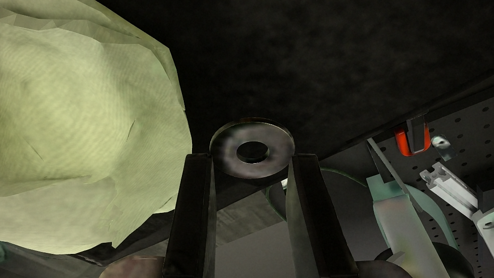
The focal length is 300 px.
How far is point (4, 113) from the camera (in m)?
0.140
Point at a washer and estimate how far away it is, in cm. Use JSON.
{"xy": [221, 151], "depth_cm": 7.7}
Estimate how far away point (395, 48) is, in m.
0.173
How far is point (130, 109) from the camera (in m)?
0.143
